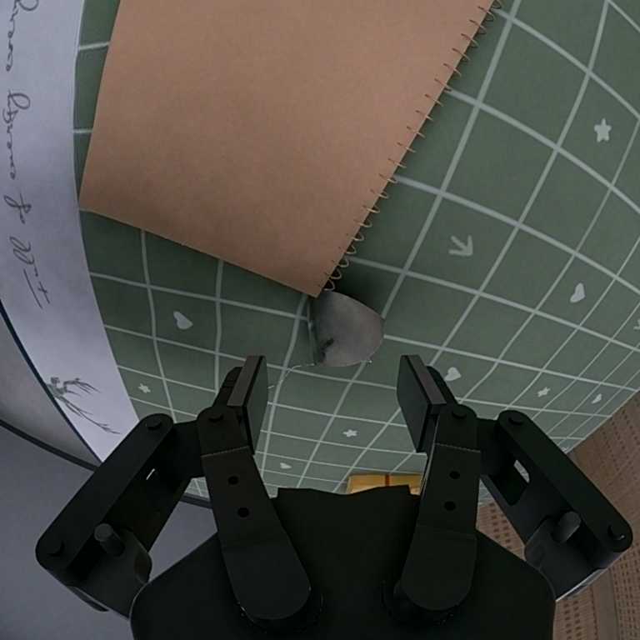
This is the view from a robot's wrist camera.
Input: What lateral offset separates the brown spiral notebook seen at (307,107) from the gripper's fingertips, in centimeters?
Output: Left by 1.1 centimeters.
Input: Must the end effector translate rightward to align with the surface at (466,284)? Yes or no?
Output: Yes.
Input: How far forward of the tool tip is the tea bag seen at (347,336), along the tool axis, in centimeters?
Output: 3.2 centimeters.
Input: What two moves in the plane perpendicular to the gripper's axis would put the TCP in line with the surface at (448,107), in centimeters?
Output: Right by 4.9 centimeters and up by 11.4 centimeters.
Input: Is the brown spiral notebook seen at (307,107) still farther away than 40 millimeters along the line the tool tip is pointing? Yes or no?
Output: No.
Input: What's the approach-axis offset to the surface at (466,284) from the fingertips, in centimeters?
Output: 4.8 centimeters.
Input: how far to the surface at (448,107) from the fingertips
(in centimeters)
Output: 12.6 centimeters.
